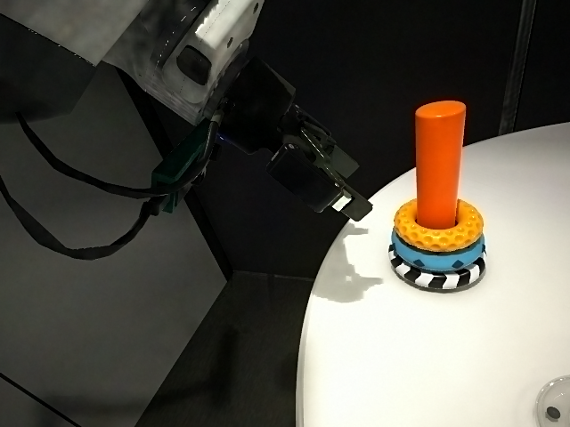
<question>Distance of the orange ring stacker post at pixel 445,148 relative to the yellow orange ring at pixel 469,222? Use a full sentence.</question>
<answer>distance from the yellow orange ring at pixel 469,222 to the orange ring stacker post at pixel 445,148 is roughly 91 millimeters</answer>
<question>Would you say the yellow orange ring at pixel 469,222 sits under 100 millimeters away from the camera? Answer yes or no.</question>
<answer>no</answer>
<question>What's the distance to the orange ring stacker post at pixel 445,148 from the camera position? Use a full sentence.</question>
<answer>The distance from the camera to the orange ring stacker post at pixel 445,148 is 258 millimeters.</answer>
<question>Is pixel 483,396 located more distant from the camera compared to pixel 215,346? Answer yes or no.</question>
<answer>no</answer>
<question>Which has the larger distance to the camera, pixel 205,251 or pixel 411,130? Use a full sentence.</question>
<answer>Out of pixel 205,251 and pixel 411,130, the one further from the camera is pixel 205,251.</answer>
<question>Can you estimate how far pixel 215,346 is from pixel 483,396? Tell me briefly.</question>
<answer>The straight-line distance between pixel 483,396 and pixel 215,346 is 1582 millimeters.</answer>
